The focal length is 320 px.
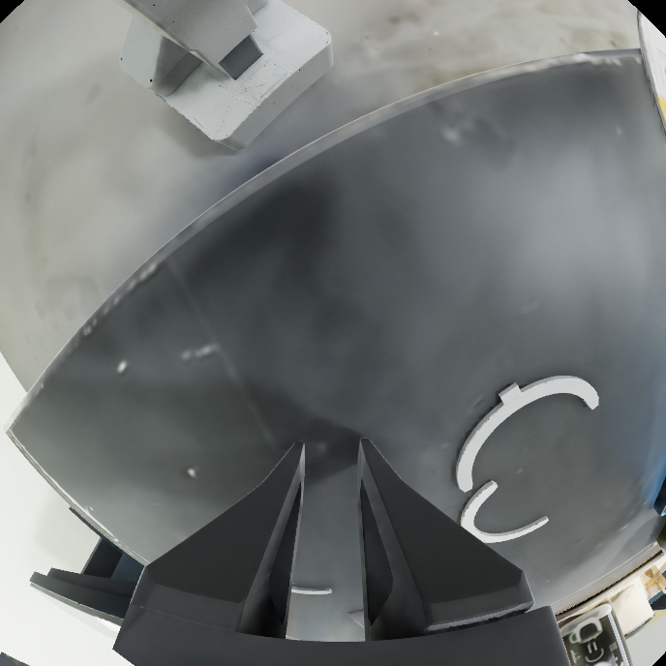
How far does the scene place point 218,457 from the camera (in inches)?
4.54

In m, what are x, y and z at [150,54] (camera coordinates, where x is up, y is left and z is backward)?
(0.791, 0.502, -0.533)

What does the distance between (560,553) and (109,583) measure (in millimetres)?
1301

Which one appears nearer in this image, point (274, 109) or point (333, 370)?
point (333, 370)

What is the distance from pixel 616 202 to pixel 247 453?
165 millimetres

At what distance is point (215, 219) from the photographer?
3.18 inches

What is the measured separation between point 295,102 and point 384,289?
120.7 cm

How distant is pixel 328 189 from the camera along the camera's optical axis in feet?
0.254

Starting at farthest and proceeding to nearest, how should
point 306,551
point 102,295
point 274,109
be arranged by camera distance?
1. point 102,295
2. point 274,109
3. point 306,551

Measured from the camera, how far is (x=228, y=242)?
0.274ft

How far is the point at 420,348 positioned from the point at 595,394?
0.271 feet

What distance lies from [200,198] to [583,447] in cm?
130.3

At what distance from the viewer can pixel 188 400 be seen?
10.5 centimetres

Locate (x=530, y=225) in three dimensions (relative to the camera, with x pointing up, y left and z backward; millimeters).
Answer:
(32, -59, -77)

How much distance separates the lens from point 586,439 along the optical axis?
0.108 metres

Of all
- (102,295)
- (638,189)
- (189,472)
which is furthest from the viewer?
(102,295)

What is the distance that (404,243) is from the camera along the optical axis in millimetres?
82

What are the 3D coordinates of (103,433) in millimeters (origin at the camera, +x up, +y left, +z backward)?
(-46, 108, -116)

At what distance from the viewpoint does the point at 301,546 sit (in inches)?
5.50

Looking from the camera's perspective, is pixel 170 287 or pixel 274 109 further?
pixel 274 109

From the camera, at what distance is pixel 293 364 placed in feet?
0.319

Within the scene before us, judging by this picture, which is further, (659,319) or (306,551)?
(306,551)

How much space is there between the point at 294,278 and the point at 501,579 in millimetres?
84
